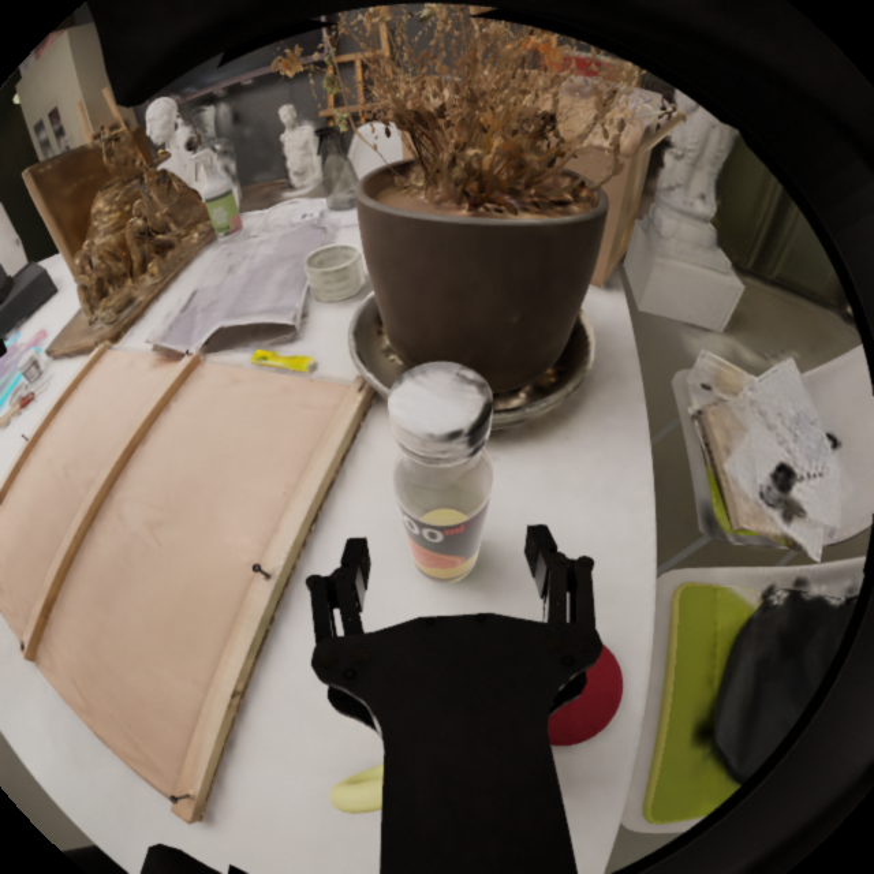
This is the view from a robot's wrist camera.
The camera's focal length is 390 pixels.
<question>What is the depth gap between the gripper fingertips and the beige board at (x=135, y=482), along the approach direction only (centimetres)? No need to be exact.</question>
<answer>17 centimetres</answer>
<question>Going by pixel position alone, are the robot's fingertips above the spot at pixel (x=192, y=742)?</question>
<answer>yes</answer>
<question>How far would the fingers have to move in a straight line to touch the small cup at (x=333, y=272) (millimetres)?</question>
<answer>433 millimetres</answer>
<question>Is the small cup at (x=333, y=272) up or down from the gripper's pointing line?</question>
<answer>up</answer>
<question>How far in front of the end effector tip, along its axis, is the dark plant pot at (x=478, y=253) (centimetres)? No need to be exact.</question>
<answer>13 centimetres</answer>
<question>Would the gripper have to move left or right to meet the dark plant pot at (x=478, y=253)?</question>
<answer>right</answer>
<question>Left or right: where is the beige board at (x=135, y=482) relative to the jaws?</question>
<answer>left</answer>
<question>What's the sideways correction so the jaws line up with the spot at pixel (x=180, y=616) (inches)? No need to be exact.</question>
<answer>left by 9 inches</answer>
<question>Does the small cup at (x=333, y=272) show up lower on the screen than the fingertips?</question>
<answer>no</answer>
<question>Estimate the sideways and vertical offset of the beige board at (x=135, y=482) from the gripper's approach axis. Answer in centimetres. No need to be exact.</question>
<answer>left by 34 centimetres and down by 7 centimetres</answer>
